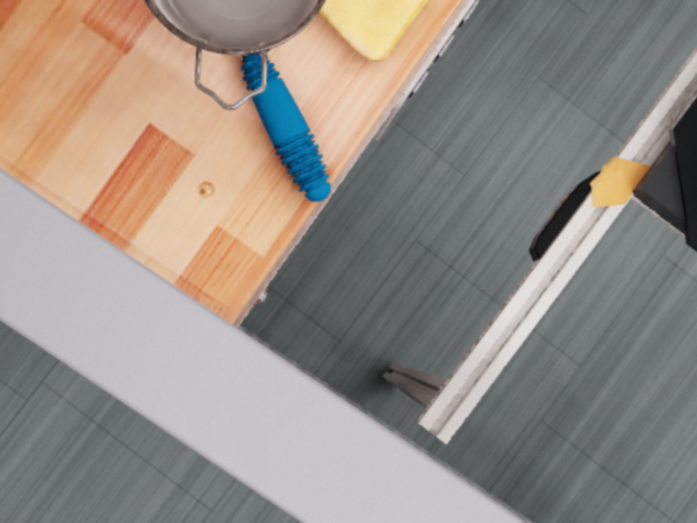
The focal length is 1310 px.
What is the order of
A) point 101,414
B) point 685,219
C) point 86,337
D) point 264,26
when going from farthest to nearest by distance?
point 101,414, point 685,219, point 264,26, point 86,337

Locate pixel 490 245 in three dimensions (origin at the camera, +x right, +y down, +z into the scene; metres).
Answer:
(0.163, -0.018, 1.508)

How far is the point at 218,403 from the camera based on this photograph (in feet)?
1.444

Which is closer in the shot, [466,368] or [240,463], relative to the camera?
[240,463]

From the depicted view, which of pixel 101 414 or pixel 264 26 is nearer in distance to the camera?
pixel 264 26

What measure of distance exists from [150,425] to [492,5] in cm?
61.9

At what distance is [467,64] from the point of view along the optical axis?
1517 mm

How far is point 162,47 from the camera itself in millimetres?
741

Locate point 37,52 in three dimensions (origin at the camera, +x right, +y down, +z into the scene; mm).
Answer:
(-175, -117, 735)

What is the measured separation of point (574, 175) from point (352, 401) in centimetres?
37.0

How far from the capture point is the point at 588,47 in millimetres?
1528

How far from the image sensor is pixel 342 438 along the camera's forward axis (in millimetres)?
442

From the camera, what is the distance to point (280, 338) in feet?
4.871

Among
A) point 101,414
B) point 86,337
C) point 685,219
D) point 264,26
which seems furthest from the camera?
point 101,414

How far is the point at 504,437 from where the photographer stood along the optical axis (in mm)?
1498

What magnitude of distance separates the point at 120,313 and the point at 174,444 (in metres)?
1.054

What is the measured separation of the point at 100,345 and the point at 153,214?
0.303 m

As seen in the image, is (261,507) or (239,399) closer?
(239,399)

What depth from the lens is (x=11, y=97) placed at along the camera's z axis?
0.733 meters

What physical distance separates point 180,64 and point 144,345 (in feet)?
1.093

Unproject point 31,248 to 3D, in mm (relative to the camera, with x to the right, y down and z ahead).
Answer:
(-106, -4, 438)

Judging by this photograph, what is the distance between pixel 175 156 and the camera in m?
0.738

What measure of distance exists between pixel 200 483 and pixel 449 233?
39.8 centimetres
